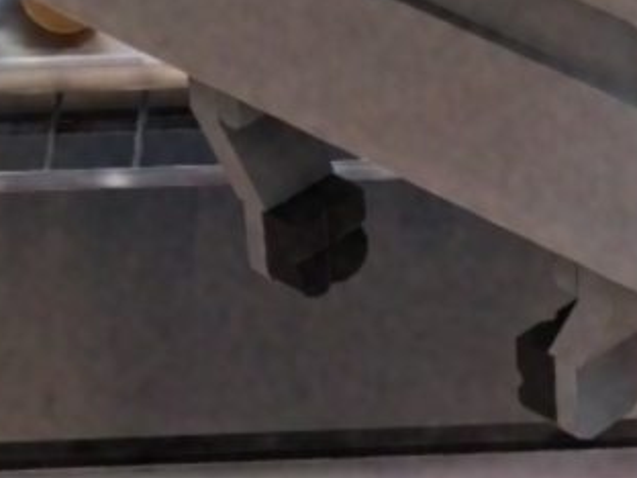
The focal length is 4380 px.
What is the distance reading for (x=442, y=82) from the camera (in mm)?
748

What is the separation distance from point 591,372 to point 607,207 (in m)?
0.05

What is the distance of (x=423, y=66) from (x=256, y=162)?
7.7 centimetres

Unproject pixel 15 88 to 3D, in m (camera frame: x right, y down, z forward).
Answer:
(-0.065, -0.032, 0.945)

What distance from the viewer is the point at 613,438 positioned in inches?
37.17

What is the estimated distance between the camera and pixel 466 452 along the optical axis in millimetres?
947

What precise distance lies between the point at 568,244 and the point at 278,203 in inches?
3.68

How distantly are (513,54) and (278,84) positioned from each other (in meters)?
0.07

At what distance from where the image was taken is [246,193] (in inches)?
32.34

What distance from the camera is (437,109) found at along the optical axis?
0.75 m

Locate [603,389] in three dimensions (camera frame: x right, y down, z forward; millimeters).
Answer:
(51, 27, 780)

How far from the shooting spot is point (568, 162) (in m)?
0.73

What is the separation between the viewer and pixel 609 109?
71.9cm

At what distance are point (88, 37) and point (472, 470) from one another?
0.13 meters

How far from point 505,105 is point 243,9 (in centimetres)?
6.4

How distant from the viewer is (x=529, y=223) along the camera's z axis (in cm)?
74.8

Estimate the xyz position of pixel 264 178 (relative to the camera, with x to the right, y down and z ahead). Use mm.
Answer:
(-10, -11, 820)

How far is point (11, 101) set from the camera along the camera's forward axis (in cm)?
108.8
